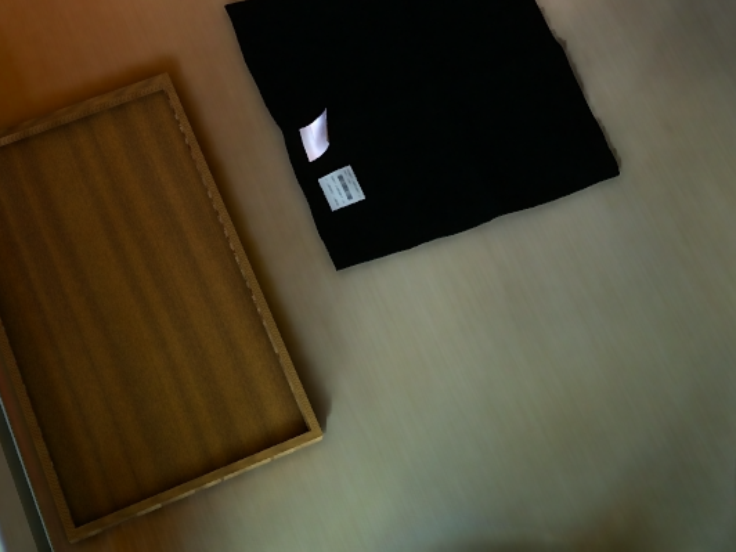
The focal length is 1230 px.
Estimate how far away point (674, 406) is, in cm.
115.9
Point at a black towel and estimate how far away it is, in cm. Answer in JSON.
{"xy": [386, 109], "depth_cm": 124.0}
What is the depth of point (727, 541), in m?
1.12
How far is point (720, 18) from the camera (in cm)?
130.7
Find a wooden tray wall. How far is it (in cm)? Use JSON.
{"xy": [216, 199], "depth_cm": 117.8}
